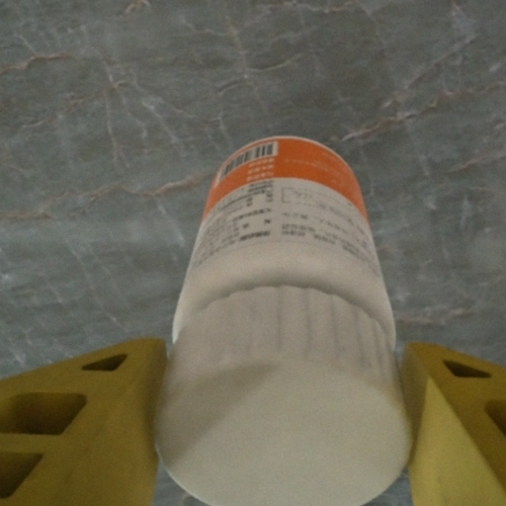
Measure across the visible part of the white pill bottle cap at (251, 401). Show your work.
Actual size ≈ 3.7 cm
Endpoints: (158, 401), (406, 401)
Size in the image = 406 - 158 = 248 px
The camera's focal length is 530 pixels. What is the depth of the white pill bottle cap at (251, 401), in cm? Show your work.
Depth = focal length × actual size / size in the image = 530 × 3.7 / 248 = 7.9 cm
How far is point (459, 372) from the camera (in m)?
0.080
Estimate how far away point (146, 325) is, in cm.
22.9
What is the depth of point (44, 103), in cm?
18.5
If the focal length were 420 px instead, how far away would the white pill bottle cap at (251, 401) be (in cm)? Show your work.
Depth = focal length × actual size / size in the image = 420 × 3.7 / 248 = 6.3 cm
